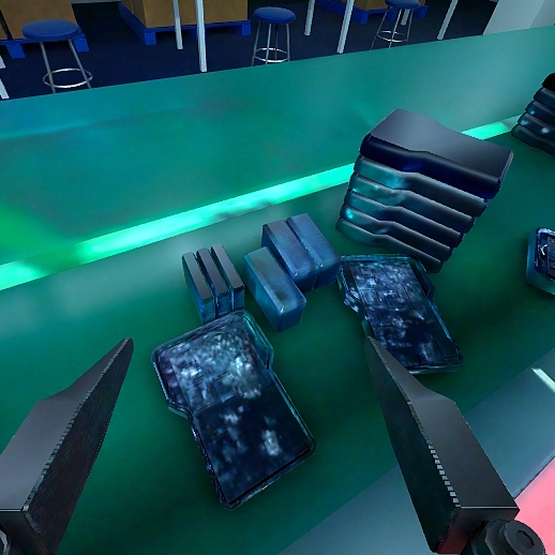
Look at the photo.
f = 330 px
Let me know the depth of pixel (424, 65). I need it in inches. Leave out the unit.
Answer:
36.5
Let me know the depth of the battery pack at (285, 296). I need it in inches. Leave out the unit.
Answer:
13.1
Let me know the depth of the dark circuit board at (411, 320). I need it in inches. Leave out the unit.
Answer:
14.4
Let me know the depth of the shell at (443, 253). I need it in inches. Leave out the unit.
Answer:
16.0
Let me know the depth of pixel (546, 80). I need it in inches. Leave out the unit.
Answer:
24.1
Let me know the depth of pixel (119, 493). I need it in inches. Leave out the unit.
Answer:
10.4
